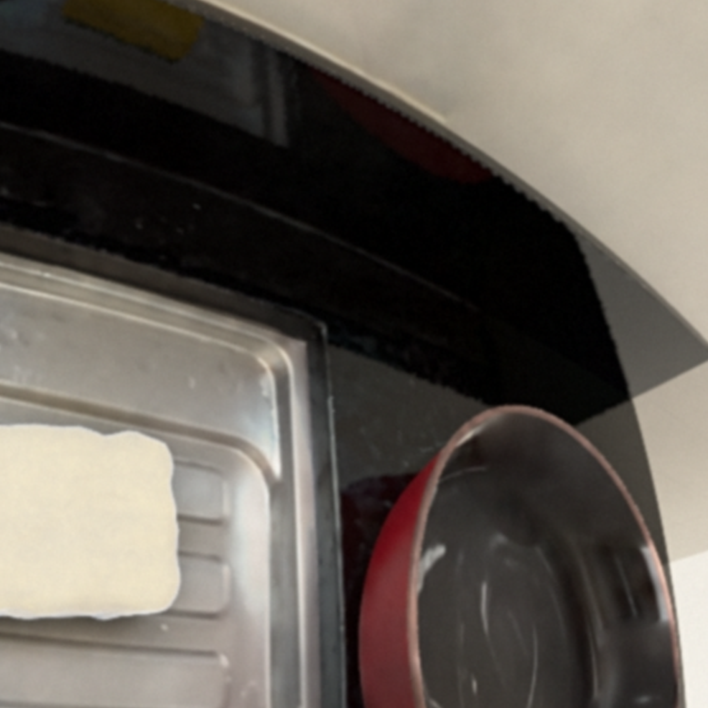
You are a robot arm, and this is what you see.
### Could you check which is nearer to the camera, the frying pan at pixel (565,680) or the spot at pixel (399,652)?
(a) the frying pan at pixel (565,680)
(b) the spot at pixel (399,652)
b

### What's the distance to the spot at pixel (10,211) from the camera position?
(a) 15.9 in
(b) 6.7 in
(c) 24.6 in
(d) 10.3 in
d

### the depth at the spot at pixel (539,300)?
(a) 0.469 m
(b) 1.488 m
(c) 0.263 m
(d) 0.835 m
a

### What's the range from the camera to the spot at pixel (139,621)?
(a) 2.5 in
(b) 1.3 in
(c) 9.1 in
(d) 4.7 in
c

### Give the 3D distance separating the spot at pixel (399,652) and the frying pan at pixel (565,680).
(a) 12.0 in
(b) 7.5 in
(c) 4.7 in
b

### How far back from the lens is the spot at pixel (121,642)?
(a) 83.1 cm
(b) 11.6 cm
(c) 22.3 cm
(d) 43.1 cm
c

